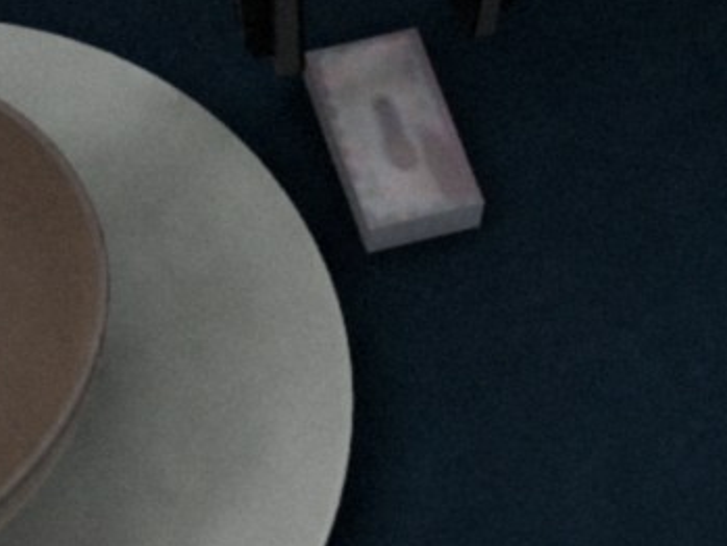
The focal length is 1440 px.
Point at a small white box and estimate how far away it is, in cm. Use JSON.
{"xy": [411, 176], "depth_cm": 36.0}
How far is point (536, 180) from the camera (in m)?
0.377
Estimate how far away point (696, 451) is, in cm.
34.4
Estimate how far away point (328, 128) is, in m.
0.369
